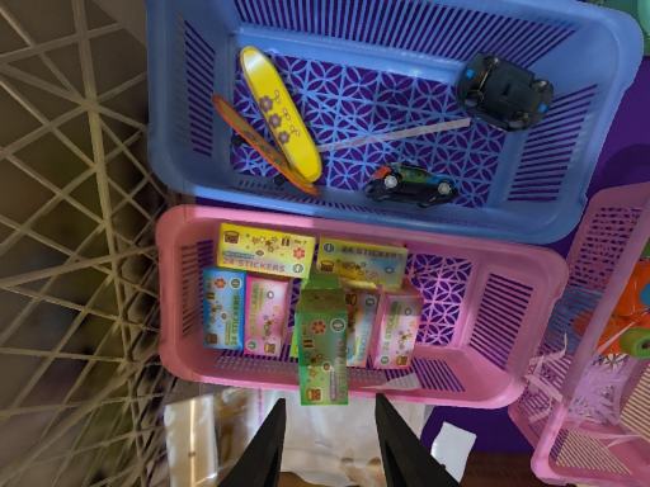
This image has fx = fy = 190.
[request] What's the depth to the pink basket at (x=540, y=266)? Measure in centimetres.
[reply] 13 cm
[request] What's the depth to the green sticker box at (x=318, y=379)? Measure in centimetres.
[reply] 12 cm
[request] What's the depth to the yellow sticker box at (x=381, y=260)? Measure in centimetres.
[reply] 14 cm
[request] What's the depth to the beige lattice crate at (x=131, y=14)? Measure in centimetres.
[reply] 11 cm
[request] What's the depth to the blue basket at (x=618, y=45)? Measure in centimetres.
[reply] 11 cm
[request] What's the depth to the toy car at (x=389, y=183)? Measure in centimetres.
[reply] 13 cm
